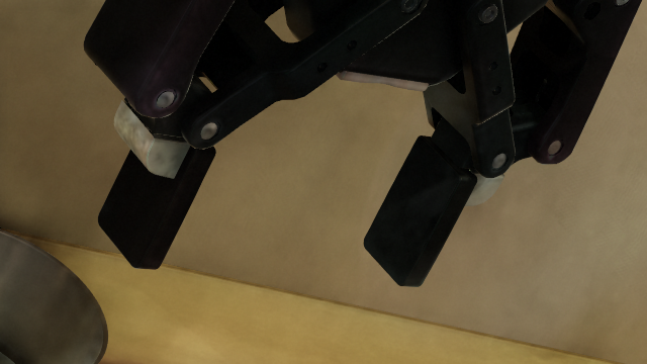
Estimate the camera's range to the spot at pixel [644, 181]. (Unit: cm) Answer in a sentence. Its depth is about 94.1cm.
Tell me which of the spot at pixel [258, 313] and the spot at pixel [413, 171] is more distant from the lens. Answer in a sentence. My answer is the spot at pixel [258, 313].
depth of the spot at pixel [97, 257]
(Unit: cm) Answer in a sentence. The camera is 85.7cm from the spot at pixel [97, 257].
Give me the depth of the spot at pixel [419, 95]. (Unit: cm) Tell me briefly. Estimated at 88.3cm.
